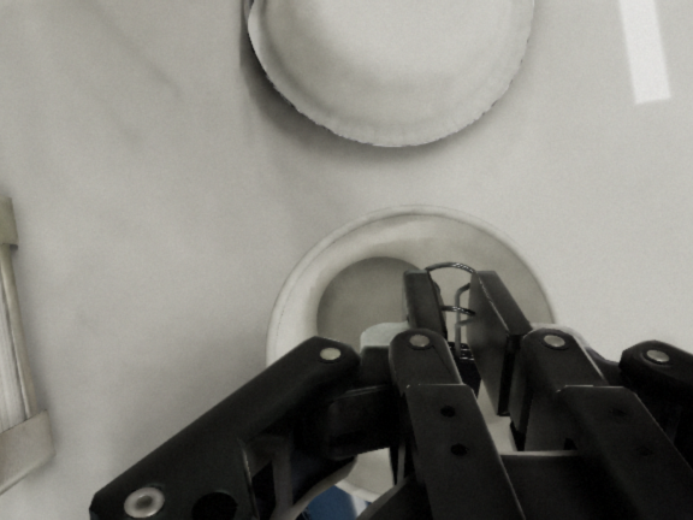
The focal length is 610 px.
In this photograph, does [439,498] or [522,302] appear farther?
[522,302]

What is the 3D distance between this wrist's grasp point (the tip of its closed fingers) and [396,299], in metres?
0.116

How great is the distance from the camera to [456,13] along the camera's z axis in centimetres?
28.7

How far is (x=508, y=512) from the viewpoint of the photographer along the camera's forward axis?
78 mm

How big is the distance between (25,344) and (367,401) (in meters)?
0.257

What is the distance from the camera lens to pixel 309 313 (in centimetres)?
25.8

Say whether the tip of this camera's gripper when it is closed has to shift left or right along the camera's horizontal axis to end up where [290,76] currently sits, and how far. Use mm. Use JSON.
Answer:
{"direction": "left", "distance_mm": 57}

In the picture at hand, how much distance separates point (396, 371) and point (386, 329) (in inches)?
1.01

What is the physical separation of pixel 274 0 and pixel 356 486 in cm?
23.4

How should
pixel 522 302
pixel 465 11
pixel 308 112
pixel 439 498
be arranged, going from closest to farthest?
pixel 439 498
pixel 522 302
pixel 465 11
pixel 308 112

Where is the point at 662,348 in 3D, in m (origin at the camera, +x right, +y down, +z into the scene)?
(0.063, 0.018, 0.125)

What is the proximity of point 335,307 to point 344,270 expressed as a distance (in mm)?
18

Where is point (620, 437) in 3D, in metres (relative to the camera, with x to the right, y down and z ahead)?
(0.040, 0.026, 0.092)

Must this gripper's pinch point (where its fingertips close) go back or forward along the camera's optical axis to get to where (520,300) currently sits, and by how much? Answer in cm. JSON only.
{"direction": "forward", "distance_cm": 2.9}

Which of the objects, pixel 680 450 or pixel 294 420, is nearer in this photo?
pixel 294 420

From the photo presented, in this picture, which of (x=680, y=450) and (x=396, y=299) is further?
(x=396, y=299)

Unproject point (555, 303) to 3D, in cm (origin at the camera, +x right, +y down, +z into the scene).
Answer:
(6.1, 1.3, 18.3)

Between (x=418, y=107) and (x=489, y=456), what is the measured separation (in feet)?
0.806

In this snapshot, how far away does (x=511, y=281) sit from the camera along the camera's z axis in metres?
0.200

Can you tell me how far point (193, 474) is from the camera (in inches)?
3.47

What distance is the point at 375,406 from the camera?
0.399 ft

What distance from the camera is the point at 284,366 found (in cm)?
11.6

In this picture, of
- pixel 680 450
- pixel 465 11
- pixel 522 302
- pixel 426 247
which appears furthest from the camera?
pixel 465 11

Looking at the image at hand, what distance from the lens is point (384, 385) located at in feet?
0.398

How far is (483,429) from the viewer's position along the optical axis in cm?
9.3

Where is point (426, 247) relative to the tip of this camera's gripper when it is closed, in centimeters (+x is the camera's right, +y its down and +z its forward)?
(0.3, -1.8, 6.5)
